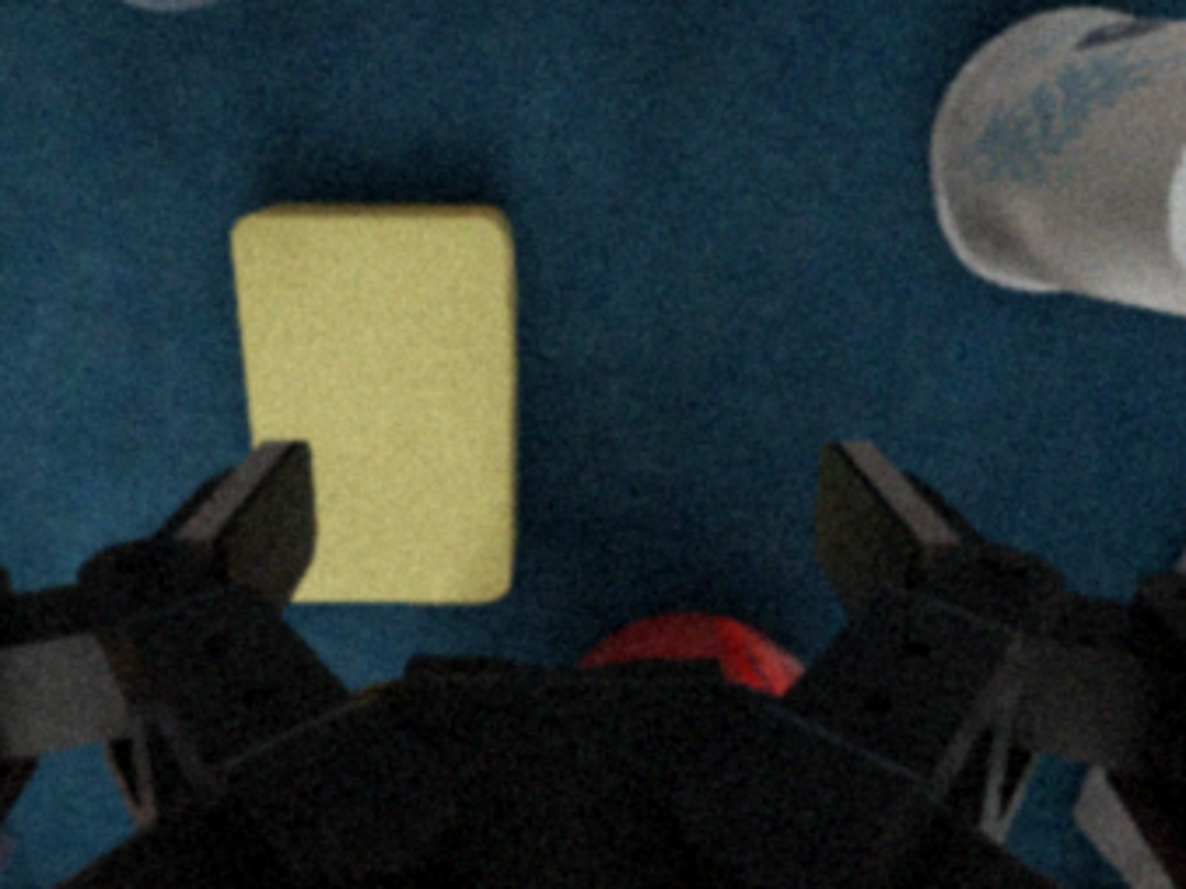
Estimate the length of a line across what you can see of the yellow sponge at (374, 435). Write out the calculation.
Real size ~ 11.2 cm
Edges: (374, 203), (374, 601)
Size in the image = 601 - 203 = 398 px
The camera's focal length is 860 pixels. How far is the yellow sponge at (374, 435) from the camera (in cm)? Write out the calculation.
Depth = focal length * real size / size in the image = 860 * 11.2 / 398 = 24.2 cm
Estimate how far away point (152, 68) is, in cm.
23.5
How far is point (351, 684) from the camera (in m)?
0.284
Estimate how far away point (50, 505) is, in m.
0.270
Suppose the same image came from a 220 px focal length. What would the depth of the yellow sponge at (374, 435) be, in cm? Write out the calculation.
Depth = focal length * real size / size in the image = 220 * 11.2 / 398 = 6.2 cm
